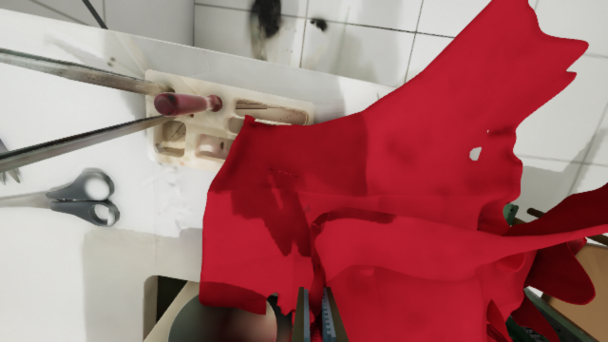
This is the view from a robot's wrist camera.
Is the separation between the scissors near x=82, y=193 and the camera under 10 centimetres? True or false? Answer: false
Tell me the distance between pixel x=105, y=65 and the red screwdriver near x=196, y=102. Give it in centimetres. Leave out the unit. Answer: 10.7
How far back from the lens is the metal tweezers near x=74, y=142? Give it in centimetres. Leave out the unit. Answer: 10.7
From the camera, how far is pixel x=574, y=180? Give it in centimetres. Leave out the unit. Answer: 98.9
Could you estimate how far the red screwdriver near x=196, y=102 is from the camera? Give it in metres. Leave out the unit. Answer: 0.138
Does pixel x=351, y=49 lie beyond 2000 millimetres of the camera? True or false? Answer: false
